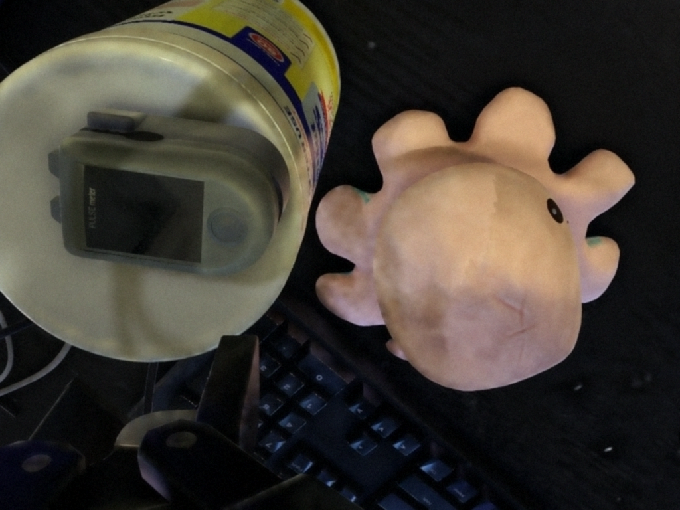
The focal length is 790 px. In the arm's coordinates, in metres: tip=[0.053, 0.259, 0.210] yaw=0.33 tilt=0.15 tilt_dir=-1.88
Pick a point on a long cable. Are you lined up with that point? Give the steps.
Long cable: pixel (43, 372)
Going straight down, the gripper lands at: (430, 74)
Gap right in the image ≈ -0.238 m
Gap up in the image ≈ -0.211 m
Image right, in the arm's axes = (cos(yaw), sin(yaw)) = (cos(0.33), sin(0.33)) = (0.946, 0.324)
Image up, in the arm's axes = (-sin(yaw), cos(yaw)) = (-0.324, 0.946)
Move = gap right × image right + gap up × image up = -0.238 × (0.946, 0.324) + (-0.211) × (-0.324, 0.946) = (-0.157, -0.277) m
Goal = tip + move = (0.053, 0.259) + (-0.157, -0.277) = (-0.104, -0.018) m
Length of the move = √((-0.157)² + (-0.277)²) = 0.318 m
Lined up (within 0.02 m)? 0.318 ≥ 0.02, so no
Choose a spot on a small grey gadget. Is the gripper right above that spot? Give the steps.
Small grey gadget: pixel (159, 175)
Going straight down, the gripper lands at: (430, 74)
Gap right in the image ≈ -0.077 m
Gap up in the image ≈ 0.022 m (measured parallel to the ground, though from here the point appears below the landing spot)
Image right, in the arm's axes = (cos(yaw), sin(yaw)) = (cos(0.33), sin(0.33)) = (0.946, 0.324)
Image up, in the arm's axes = (-sin(yaw), cos(yaw)) = (-0.324, 0.946)
Move = gap right × image right + gap up × image up = -0.077 × (0.946, 0.324) + 0.022 × (-0.324, 0.946) = (-0.080, -0.004) m
Goal = tip + move = (0.053, 0.259) + (-0.080, -0.004) = (-0.027, 0.255) m
Length of the move = √((-0.080)² + (-0.004)²) = 0.080 m
Lined up (within 0.02 m)? 0.080 ≥ 0.02, so no
